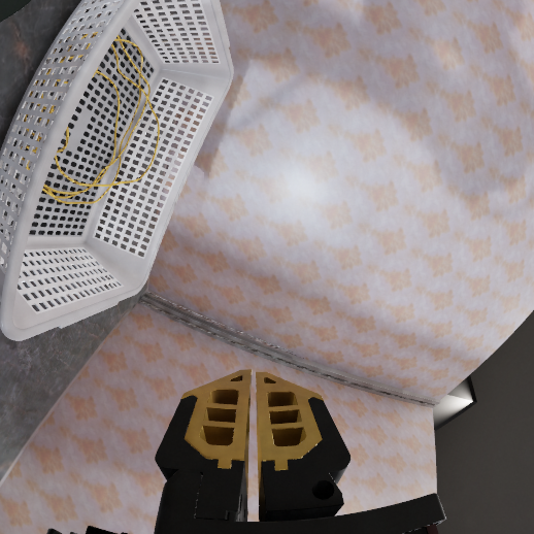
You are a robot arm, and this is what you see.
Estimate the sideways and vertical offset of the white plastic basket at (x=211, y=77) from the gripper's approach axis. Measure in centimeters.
The gripper should go 6.0cm to the left and 18.0cm up.
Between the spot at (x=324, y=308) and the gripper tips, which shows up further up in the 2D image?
In the 2D image, the spot at (x=324, y=308) appears further up.
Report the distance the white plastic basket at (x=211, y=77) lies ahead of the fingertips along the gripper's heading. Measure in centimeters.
That'd be 35.1cm.
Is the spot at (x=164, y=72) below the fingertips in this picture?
No.
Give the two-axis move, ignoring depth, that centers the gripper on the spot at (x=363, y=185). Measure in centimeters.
I'd say 19.3cm to the right and 1.2cm up.
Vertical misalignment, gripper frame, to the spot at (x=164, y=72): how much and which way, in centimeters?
Roughly 19.3cm up.
